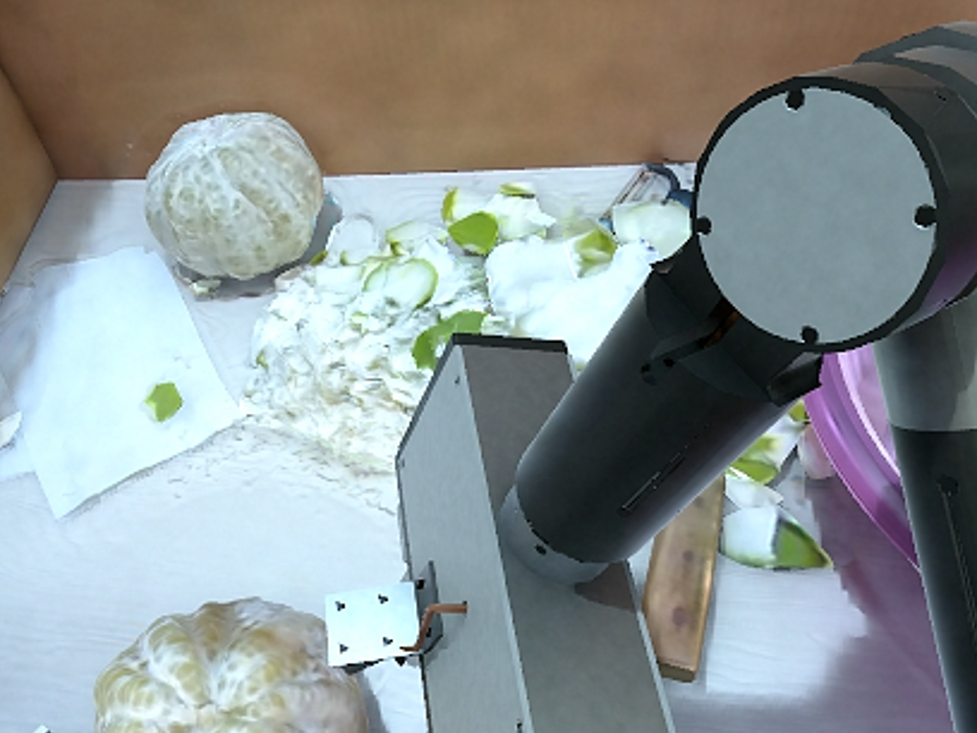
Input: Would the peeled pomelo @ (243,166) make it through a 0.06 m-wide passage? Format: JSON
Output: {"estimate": false}
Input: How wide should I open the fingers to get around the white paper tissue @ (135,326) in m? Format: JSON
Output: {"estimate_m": 0.132}
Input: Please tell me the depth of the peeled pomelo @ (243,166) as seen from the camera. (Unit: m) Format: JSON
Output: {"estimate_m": 0.569}
